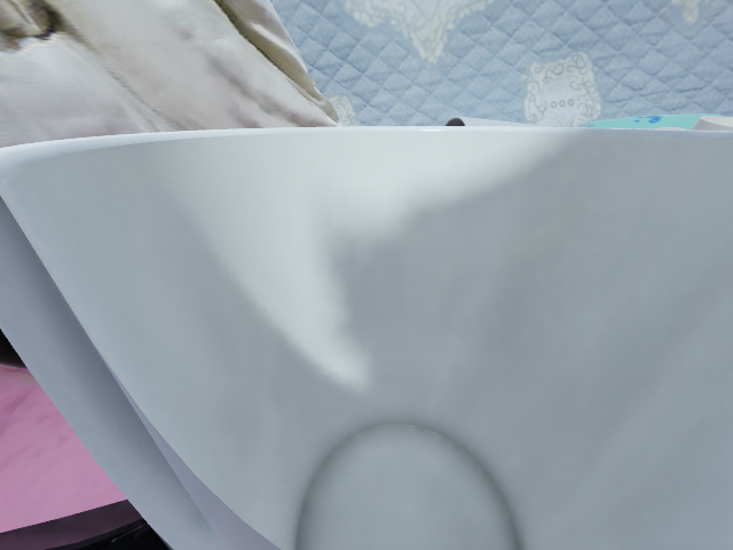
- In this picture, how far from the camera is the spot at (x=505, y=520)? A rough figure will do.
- 3 inches
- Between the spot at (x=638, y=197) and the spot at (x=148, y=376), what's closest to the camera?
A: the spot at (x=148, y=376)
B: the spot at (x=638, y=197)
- A
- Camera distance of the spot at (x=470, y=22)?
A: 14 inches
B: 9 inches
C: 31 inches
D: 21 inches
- A
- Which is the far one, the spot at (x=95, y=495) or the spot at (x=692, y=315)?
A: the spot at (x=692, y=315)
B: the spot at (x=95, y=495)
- B
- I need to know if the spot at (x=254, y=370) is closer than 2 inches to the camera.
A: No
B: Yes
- A
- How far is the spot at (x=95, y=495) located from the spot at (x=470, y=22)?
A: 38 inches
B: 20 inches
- B
